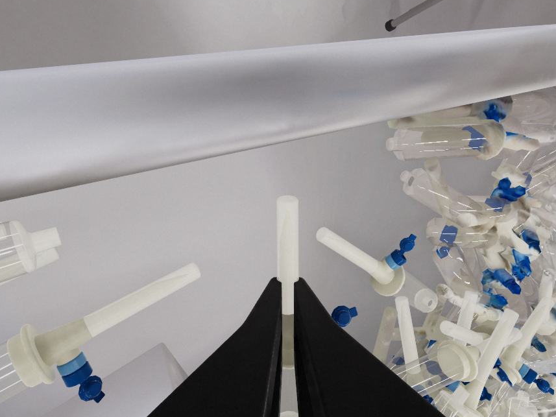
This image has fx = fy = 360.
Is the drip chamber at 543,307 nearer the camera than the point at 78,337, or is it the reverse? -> point at 78,337
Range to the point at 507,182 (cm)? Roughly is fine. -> 18
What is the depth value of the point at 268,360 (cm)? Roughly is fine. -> 6
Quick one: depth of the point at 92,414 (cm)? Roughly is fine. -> 12
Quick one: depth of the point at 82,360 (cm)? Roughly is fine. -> 11
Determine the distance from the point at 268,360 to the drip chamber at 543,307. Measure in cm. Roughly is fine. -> 20
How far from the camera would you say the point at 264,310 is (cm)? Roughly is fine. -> 9
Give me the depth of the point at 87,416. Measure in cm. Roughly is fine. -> 12
